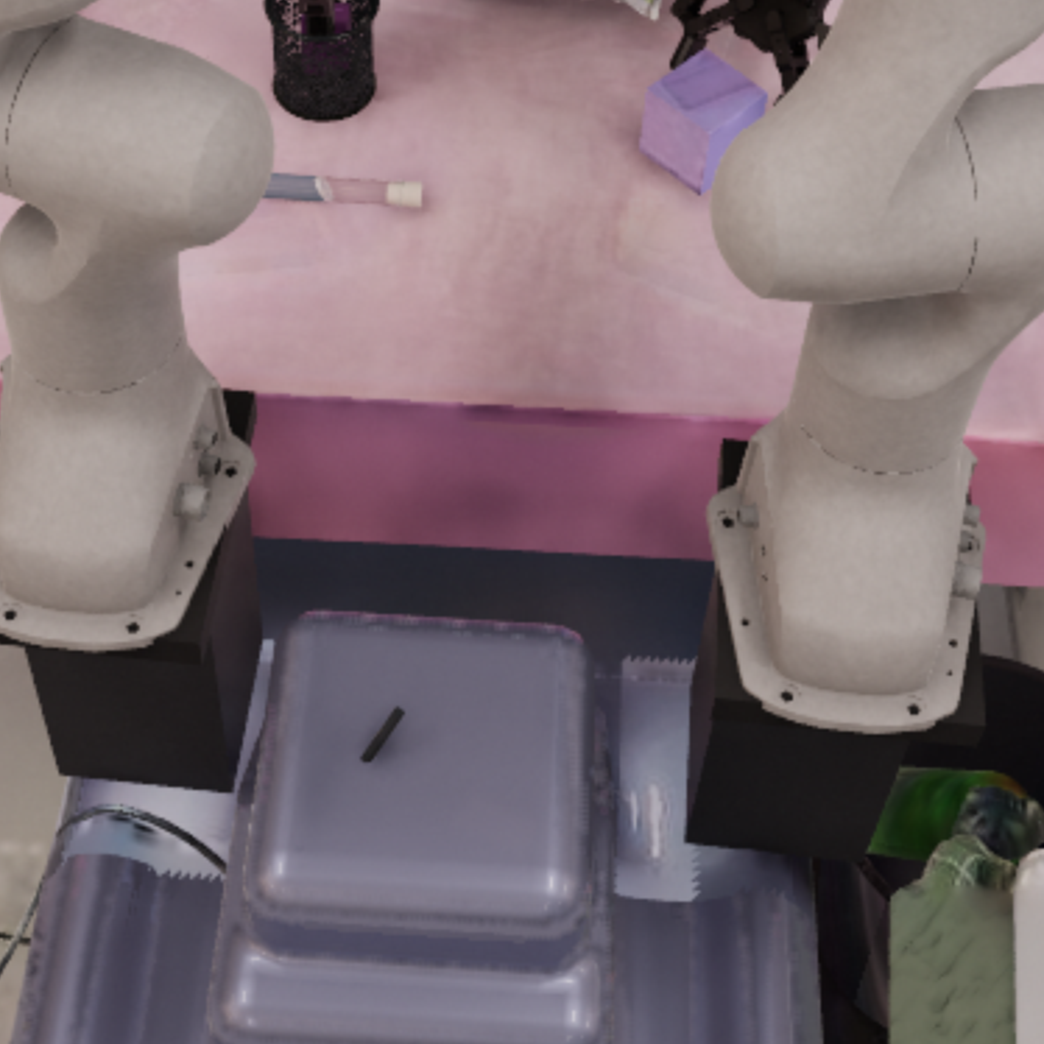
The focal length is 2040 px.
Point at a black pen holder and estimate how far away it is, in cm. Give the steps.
Location: (311, 87)
Endpoints: (274, 44), (374, 44)
Size in pixels = 374 - 274 = 100 px
Physical size ≈ 7.9 cm
Depth = focal length * physical size / size in pixels = 2040 * 7.9 / 100 = 161.2 cm
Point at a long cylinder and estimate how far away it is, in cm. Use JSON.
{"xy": [361, 191], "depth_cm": 157.6}
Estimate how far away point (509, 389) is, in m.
1.48
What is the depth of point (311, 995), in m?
1.23
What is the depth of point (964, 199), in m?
1.08
